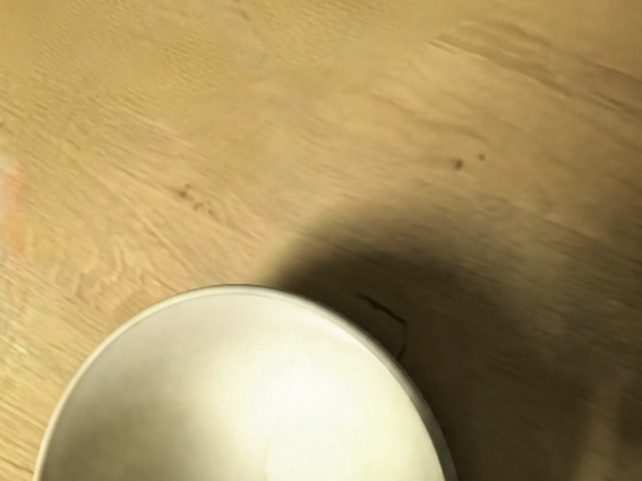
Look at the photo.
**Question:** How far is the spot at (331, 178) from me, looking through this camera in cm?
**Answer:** Along the camera's viewing axis, the spot at (331, 178) is 25.7 centimeters out.

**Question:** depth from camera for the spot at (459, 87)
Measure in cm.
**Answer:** The photo places the spot at (459, 87) at a depth of 23.8 centimeters.

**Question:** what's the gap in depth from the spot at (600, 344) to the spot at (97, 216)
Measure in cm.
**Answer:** Seen from the camera, the spot at (97, 216) lies further off than the spot at (600, 344) by about 10.6 centimeters.

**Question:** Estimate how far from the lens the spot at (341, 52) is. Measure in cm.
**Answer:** The spot at (341, 52) sits 26.3 centimeters from the camera.

